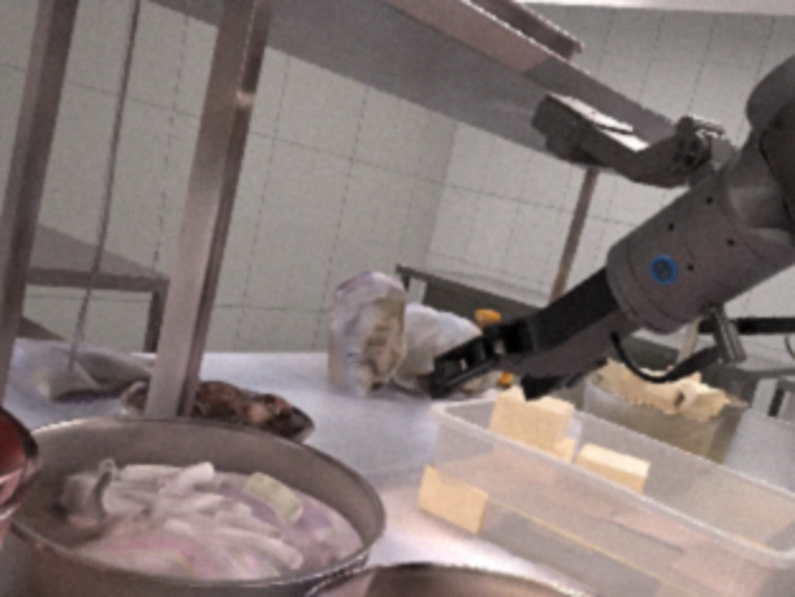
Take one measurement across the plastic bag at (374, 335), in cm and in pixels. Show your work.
True size: about 12.2 cm
Edges: (327, 335), (403, 335)
Apparent size = 403 - 327 = 76 px
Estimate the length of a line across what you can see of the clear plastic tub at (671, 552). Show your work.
True size: about 35.1 cm
Edges: (437, 447), (794, 591)
Apparent size = sqrt((794 - 437)^2 + (591 - 447)^2) = 385 px
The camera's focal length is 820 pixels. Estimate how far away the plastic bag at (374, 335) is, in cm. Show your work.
Distance from the camera = focal length * true size / apparent size = 820 * 12.2 / 76 = 131.6 cm
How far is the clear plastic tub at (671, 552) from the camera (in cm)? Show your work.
Distance from the camera = focal length * true size / apparent size = 820 * 35.1 / 385 = 74.8 cm
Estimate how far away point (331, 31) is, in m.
0.71
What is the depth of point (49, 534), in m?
0.41
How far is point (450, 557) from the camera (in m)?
0.77
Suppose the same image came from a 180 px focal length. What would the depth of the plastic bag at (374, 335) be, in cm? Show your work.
Distance from the camera = focal length * true size / apparent size = 180 * 12.2 / 76 = 28.9 cm
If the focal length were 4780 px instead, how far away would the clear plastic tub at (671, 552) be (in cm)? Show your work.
Distance from the camera = focal length * true size / apparent size = 4780 * 35.1 / 385 = 435.8 cm
